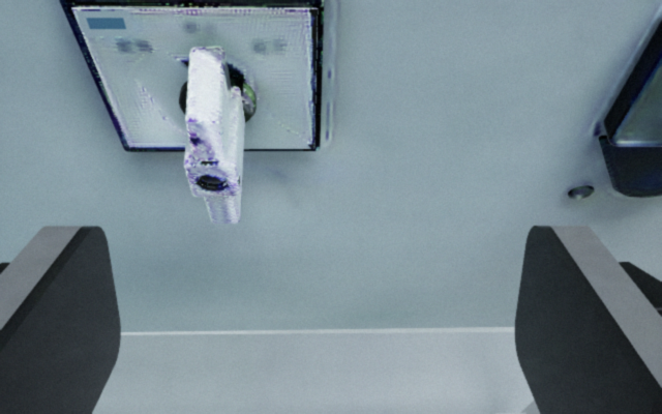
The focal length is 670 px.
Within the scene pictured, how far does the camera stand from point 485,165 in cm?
19.3

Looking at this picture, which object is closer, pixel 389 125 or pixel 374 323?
pixel 389 125

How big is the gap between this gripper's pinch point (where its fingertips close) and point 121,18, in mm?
75

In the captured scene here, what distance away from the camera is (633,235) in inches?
9.21

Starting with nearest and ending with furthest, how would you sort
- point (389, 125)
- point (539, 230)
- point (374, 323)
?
point (539, 230)
point (389, 125)
point (374, 323)

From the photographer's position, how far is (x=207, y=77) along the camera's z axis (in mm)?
133

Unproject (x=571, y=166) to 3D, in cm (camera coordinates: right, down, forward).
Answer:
(7.0, -1.2, 19.5)

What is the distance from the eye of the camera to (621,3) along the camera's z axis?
14.2 cm

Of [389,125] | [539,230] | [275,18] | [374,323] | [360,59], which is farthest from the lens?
[374,323]

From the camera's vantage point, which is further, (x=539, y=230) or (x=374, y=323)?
(x=374, y=323)

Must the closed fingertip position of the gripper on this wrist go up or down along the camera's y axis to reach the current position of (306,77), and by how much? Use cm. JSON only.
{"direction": "up", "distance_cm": 4.1}

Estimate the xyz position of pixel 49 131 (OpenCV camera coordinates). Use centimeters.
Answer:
(-7.4, -2.0, 17.4)

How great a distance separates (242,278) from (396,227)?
0.220ft

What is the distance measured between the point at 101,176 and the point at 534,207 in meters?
0.134

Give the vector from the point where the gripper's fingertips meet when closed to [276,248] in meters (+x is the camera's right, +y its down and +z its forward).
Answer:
(-0.017, 0.003, 0.141)

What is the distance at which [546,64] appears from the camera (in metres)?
0.158

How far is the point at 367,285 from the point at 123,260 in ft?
0.304

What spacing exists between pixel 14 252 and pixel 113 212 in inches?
1.87

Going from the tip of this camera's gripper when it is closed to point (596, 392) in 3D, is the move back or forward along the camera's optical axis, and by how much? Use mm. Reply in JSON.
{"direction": "back", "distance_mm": 24}

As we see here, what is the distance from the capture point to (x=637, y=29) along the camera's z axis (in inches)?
5.87

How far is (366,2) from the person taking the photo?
0.140 meters

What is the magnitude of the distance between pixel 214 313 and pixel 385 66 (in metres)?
0.161

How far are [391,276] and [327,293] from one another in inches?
1.12

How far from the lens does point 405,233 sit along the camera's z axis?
8.96 inches

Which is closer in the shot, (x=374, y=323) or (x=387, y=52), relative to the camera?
(x=387, y=52)

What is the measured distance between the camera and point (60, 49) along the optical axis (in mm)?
149

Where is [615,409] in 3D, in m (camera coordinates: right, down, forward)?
(0.027, 0.020, 0.064)
